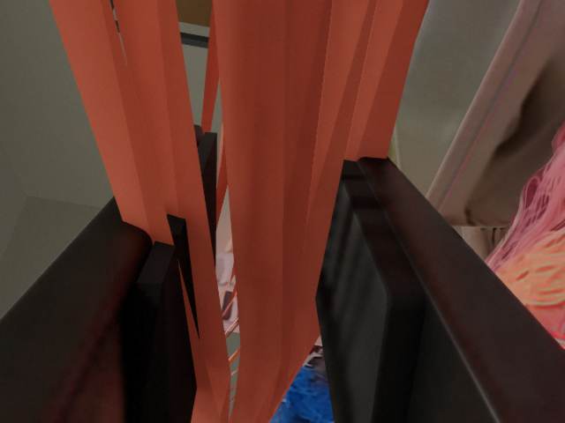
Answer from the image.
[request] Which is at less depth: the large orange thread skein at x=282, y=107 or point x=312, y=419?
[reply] the large orange thread skein at x=282, y=107
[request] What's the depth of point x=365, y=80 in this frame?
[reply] around 0.069 m
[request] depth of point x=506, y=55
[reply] around 0.361 m
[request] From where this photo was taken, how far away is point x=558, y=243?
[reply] around 0.300 m
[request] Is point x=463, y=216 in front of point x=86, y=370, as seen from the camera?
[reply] no
